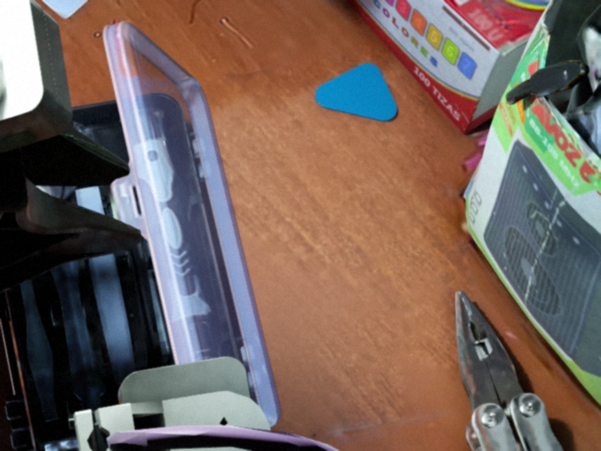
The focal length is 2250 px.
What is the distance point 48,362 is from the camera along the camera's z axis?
0.89m

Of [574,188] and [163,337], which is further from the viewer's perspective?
[163,337]

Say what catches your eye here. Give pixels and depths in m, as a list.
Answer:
- pry tools (79, 356): 0.897 m
- silver folding multitool pliers (522, 420): 0.917 m
- blue opening pick (342, 90): 0.990 m

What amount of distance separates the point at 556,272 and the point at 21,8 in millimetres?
295

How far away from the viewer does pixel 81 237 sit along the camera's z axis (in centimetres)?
81.0

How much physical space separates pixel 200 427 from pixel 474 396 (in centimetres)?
26.3

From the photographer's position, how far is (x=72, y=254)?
32.45 inches

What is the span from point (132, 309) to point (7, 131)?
0.25m

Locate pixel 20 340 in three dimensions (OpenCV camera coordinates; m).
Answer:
(-0.114, 0.047, 0.914)

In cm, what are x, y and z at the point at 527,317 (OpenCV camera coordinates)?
(9.6, 3.9, 95.6)

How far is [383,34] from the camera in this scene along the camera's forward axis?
3.267 ft

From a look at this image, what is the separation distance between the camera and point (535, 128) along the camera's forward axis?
850mm

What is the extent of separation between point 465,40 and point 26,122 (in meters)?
0.30

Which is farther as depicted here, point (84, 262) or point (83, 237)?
point (84, 262)

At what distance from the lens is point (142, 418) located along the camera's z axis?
723mm

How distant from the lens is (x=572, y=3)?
901mm

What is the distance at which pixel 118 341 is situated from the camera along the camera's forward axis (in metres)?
0.90

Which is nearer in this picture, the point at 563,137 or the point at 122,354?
the point at 563,137
